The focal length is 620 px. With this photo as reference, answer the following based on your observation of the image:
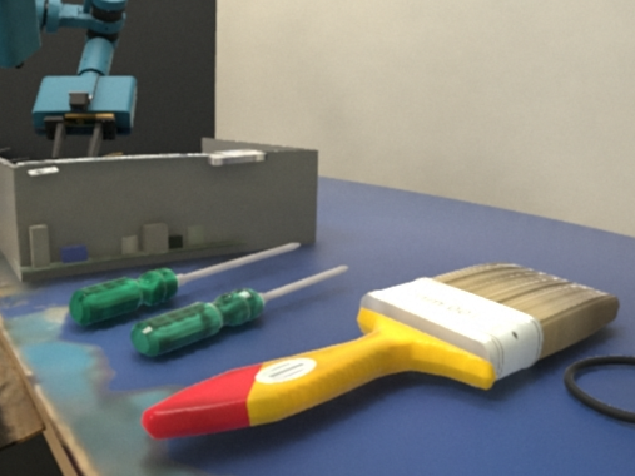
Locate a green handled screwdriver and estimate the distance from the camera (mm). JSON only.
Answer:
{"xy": [107, 298], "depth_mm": 375}

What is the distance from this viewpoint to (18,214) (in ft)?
1.49

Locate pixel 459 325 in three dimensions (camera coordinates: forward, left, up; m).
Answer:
(0.311, -0.073, -0.044)

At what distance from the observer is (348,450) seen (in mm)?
246

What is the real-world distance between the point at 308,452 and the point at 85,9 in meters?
0.89

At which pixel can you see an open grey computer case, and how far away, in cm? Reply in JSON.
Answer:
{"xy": [189, 209], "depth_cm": 54.2}

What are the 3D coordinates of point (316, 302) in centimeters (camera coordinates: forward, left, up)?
(44.0, 0.1, -4.6)

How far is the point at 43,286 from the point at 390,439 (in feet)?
1.06

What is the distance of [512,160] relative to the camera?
91.6 centimetres

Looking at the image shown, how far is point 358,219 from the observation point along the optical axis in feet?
2.54

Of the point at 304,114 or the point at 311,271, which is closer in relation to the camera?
the point at 311,271

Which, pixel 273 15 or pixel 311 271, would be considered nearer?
pixel 311 271

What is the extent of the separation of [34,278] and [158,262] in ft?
0.36

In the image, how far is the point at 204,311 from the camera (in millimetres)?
357

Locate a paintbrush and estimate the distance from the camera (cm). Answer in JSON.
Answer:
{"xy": [469, 310], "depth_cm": 33.5}

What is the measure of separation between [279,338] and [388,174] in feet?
2.56

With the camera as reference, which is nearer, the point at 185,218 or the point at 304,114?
the point at 185,218

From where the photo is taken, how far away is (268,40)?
133.3 cm

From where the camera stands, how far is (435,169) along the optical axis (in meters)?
1.03

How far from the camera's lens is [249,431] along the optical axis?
0.845ft
